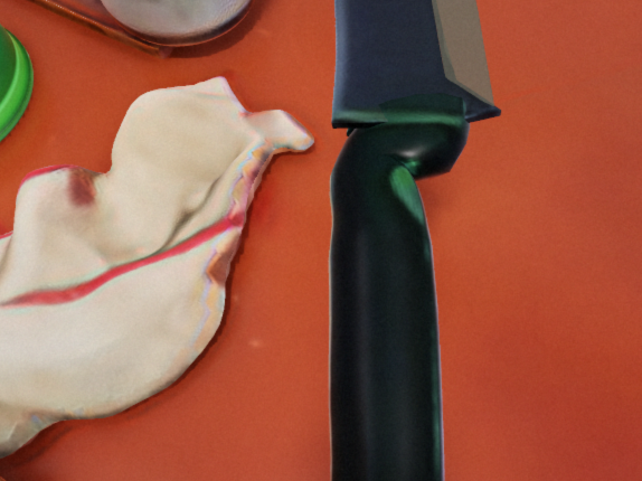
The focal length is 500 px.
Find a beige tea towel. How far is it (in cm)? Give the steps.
Position in the image: (110, 284)
Opposite edges: (54, 165), (176, 379)
Span in pixels = sqrt((176 - 54)**2 + (379 - 165)**2) = 246 px
Real span ~ 10.0 cm
Distance from the camera = focal length * real span / span in pixels = 500 * 10.0 / 246 = 20.3 cm
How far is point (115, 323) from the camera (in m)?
0.194
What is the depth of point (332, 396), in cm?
12.4
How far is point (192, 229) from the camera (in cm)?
21.9
